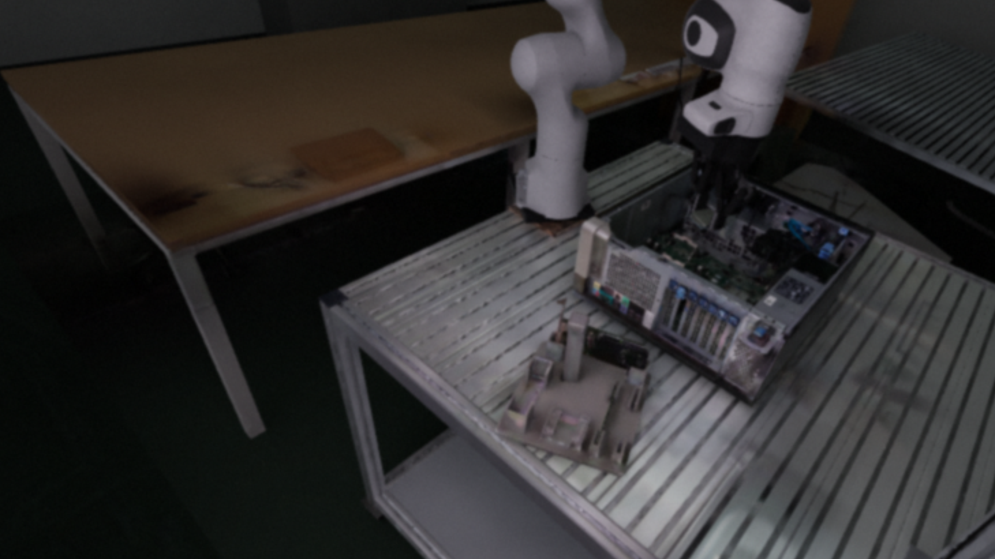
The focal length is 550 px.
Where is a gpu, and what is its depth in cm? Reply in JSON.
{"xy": [627, 352], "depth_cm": 92.9}
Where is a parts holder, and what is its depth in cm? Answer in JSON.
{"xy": [552, 387], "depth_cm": 92.9}
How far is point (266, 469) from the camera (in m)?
1.64
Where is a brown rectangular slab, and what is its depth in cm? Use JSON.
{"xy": [356, 142], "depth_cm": 165.4}
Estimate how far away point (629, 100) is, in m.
2.28
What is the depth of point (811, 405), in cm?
98.2
